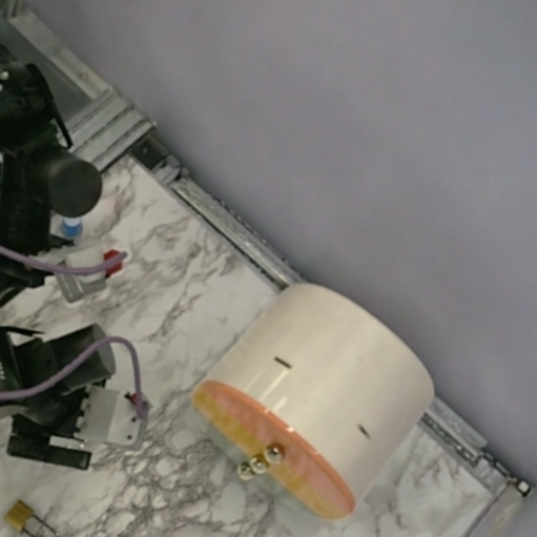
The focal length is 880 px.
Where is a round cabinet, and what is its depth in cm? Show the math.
Pixel: (315, 410)
Edges: (234, 344), (391, 457)
Size in the image = sqrt((391 - 234)^2 + (457 - 344)^2) = 193 px
Physical size: about 21.5 cm
Distance from the camera = focal length * physical size / size in the image = 880 * 21.5 / 193 = 98.0 cm
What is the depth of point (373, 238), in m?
1.126
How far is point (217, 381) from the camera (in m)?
0.994
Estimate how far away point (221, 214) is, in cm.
131.4
